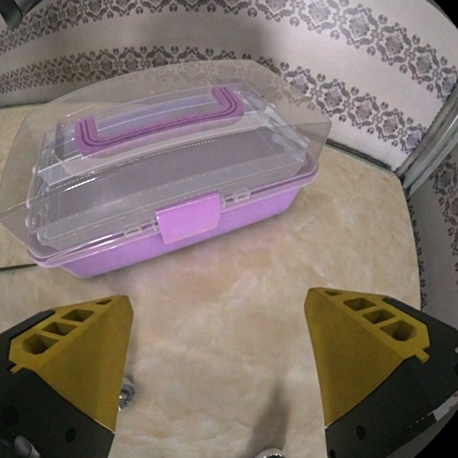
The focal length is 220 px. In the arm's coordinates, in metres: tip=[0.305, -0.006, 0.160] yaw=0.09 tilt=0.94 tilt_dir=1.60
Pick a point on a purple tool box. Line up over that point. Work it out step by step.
Purple tool box: at (199, 129)
Where the gripper would land: (208, 319)
Offset right in the picture ≈ -0.009 m
Offset up in the picture ≈ 0.092 m
Picture right, in the arm's axes = (cos(yaw), sin(yaw)) = (cos(0.09), sin(0.09)) = (0.996, 0.090)
Picture up, in the arm's axes = (-sin(yaw), cos(yaw)) = (-0.090, 0.996)
Move = offset right × picture right + offset up × picture up = -0.009 × (0.996, 0.090) + 0.092 × (-0.090, 0.996) = (-0.017, 0.091) m
Target = tip + move = (0.305, -0.006) + (-0.017, 0.091) = (0.288, 0.085) m
Length of the move = √((-0.017)² + 0.091²) = 0.093 m
Lined up already (within 0.02 m)? 0.093 ≥ 0.02, so no
